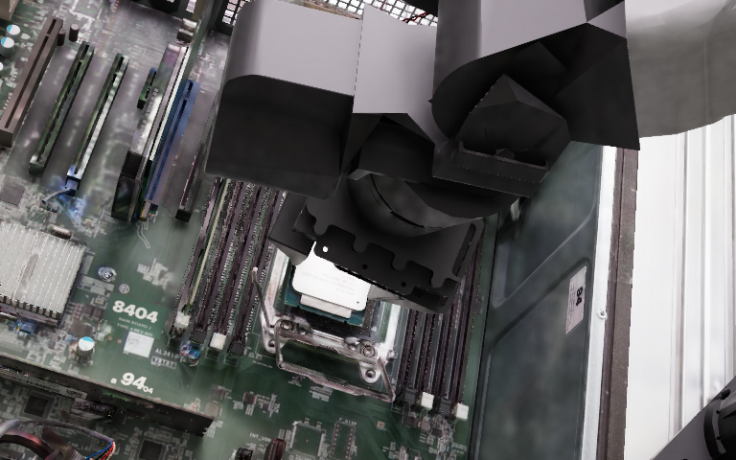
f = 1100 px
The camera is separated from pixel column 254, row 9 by 39.0 centimetres.
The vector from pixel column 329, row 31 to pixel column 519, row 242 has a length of 29.0 centimetres.
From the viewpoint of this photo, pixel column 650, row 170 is 77.6 centimetres away.
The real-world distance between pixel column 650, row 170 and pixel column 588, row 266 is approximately 26.9 centimetres.
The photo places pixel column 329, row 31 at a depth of 39.1 centimetres.
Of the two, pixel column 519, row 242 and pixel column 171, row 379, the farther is pixel column 519, row 242.
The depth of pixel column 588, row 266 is 53.0 centimetres.
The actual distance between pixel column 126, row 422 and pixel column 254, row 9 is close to 24.5 centimetres.
